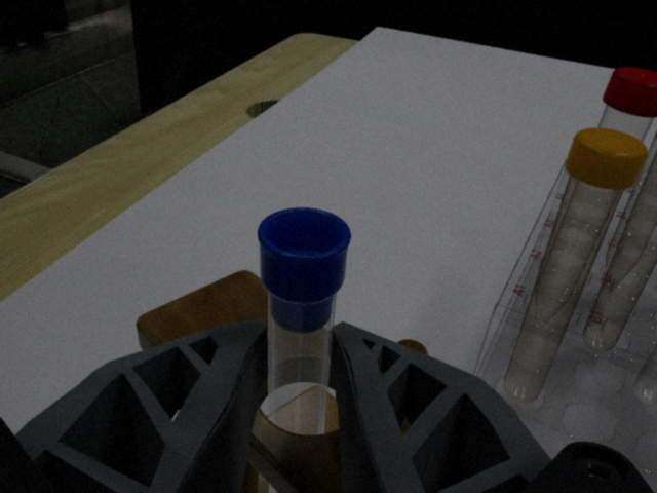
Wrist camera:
**Question:** What distance separates the spot at pixel column 636, row 62 from the orange capped tube at pixel column 577, row 203?
A: 188.8 centimeters
B: 269.6 centimeters
C: 132.2 centimeters
D: 384.9 centimeters
**Answer:** C

**Question:** Of the spot at pixel column 175, row 92 and the orange capped tube at pixel column 577, row 203, which has the smaller depth?
A: the spot at pixel column 175, row 92
B: the orange capped tube at pixel column 577, row 203
**Answer:** B

**Question:** what depth is the spot at pixel column 144, row 224 at
A: 55.1 centimeters
B: 33.2 centimeters
**Answer:** B

**Question:** The spot at pixel column 245, row 141 and the spot at pixel column 297, row 100: which of them is farther from the lens?
A: the spot at pixel column 297, row 100
B: the spot at pixel column 245, row 141
**Answer:** A

**Question:** Estimate depth: the spot at pixel column 267, row 17.
A: 50.5 centimeters
B: 91.0 centimeters
C: 163.9 centimeters
D: 28.1 centimeters
**Answer:** C

**Question:** For this image, is the camera closer to the spot at pixel column 429, row 181 or not, when compared with the spot at pixel column 636, row 62?
A: Yes
B: No
**Answer:** A

